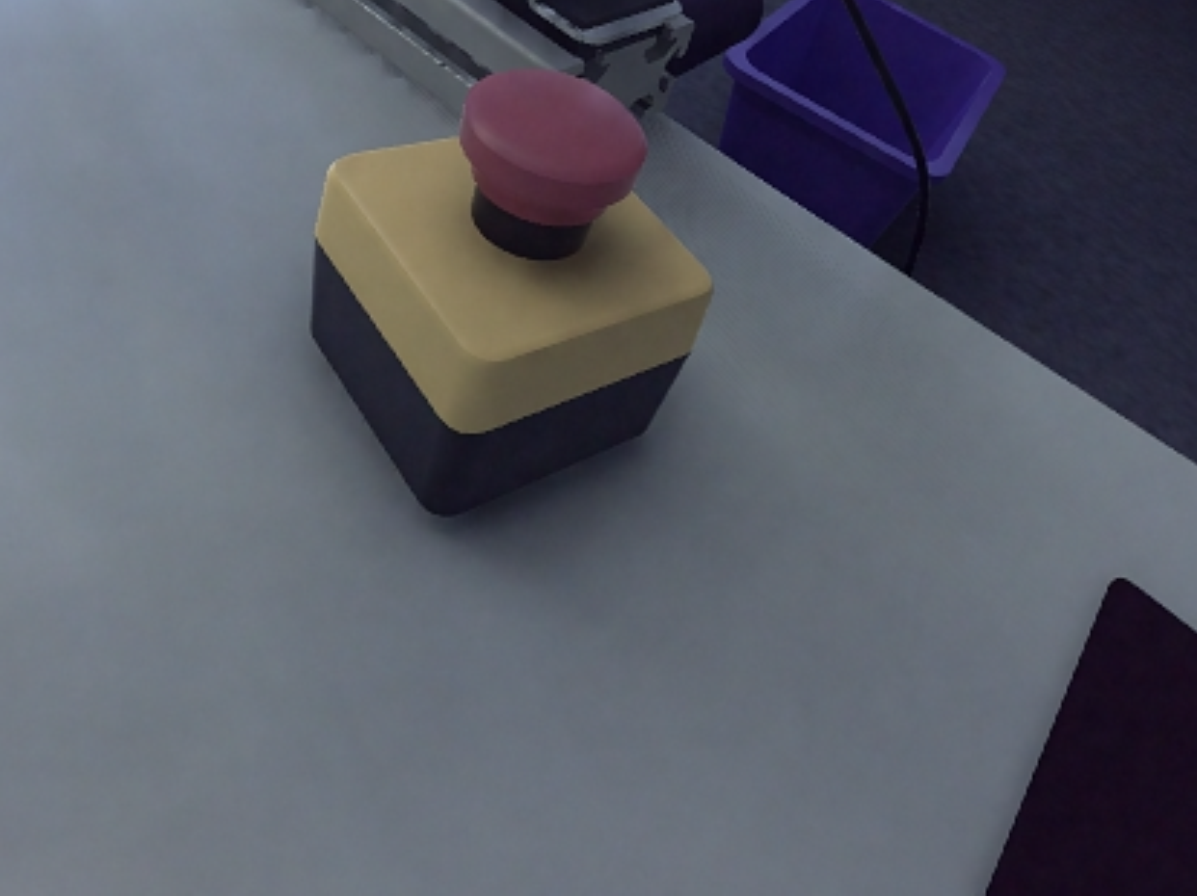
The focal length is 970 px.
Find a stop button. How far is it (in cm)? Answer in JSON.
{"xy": [458, 267], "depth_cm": 20.8}
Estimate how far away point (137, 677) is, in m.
0.186
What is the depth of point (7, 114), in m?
0.278
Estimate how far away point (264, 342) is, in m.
0.250
